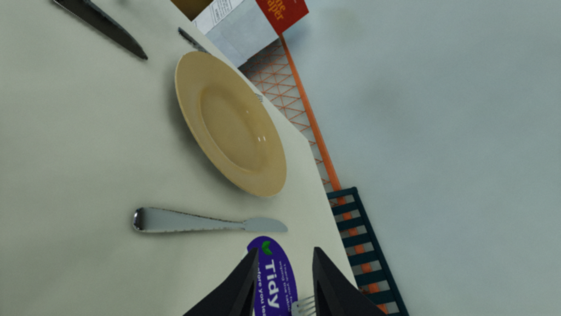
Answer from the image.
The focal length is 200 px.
- Give me the depth of the yellow plate at (253, 137).
(1) 20.3 centimeters
(2) 60.6 centimeters
(3) 11.8 centimeters
(4) 35.1 centimeters
- 4
- How far into the scene is the dark green slatted chair at (373, 297), counting from the camera?
(1) 64.0 centimeters
(2) 33.7 centimeters
(3) 9.3 centimeters
(4) 17.7 centimeters
- 1
- What's the spatial distance between the silver knife at (141, 218) and the dark green slatted chair at (373, 297)?
(1) 153.0 centimeters
(2) 75.9 centimeters
- 2
- Tell me if the silver fork at (295, 309) is beyond 60 centimeters from the camera.
(1) Yes
(2) No
- 2
- The yellow plate at (253, 137) and the white box at (236, 19): distance?
(1) 103.2 centimeters
(2) 182.5 centimeters
(3) 322.7 centimeters
- 1
- How far does the camera sit from pixel (62, 226)?
(1) 5.0 centimeters
(2) 7.4 centimeters
(3) 11.0 centimeters
(4) 16.3 centimeters
- 3
